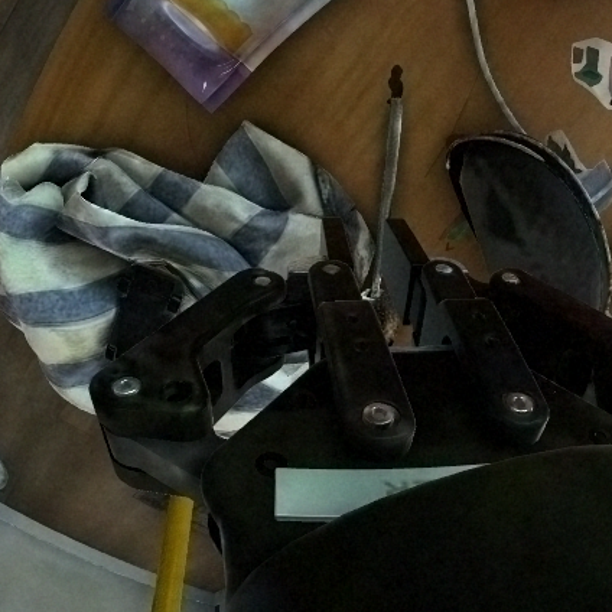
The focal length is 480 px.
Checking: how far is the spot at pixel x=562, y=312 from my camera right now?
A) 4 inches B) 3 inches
A
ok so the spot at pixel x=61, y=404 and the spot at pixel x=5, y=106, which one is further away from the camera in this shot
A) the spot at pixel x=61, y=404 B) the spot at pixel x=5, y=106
A
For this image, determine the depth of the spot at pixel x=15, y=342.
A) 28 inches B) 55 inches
B
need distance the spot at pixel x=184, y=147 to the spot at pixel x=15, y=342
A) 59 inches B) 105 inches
A
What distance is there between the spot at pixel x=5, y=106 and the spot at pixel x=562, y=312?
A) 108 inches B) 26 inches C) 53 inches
C
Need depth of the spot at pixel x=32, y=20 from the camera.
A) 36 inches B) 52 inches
A
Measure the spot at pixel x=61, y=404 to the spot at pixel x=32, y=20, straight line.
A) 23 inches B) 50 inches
B
